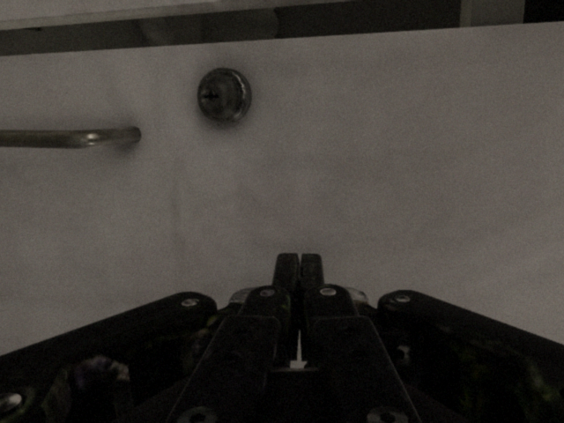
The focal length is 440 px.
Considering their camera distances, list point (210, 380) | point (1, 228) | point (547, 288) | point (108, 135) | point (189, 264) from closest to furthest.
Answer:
point (210, 380)
point (547, 288)
point (108, 135)
point (189, 264)
point (1, 228)

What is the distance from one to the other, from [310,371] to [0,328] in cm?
27.1

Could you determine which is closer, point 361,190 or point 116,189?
point 361,190

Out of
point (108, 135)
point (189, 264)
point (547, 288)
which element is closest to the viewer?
point (547, 288)

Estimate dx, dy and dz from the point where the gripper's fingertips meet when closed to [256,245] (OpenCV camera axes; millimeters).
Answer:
(-18, -9, 44)

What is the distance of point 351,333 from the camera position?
0.08m

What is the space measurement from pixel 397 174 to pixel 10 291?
23.7cm

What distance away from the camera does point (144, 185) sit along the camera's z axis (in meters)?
0.22

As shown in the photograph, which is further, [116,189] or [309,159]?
[116,189]

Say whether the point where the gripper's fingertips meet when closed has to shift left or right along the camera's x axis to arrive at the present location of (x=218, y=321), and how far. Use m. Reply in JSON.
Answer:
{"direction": "left", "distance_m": 0.022}

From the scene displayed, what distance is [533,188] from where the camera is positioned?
0.16 m

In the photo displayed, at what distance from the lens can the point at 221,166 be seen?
20.1 cm

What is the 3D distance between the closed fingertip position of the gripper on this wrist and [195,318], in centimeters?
6.2

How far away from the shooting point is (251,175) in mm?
197

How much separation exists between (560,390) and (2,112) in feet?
0.88

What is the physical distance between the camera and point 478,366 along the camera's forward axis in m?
0.09

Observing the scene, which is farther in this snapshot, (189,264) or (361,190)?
(189,264)

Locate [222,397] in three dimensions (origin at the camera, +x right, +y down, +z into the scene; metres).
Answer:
(-0.009, 0.027, 0.066)

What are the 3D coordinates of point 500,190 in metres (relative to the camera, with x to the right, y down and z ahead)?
(0.082, -0.008, 0.162)

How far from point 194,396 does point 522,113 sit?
14.5 centimetres

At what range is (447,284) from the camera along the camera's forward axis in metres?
0.18

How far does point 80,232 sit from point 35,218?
0.03m

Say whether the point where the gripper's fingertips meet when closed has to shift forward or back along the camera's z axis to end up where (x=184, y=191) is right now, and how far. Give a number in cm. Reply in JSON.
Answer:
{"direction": "forward", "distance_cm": 5.1}

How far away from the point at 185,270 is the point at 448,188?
130 millimetres

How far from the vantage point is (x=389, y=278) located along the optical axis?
18.5 centimetres

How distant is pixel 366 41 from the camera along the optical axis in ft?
0.55

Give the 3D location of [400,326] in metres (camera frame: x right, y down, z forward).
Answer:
(0.028, 0.027, 0.102)
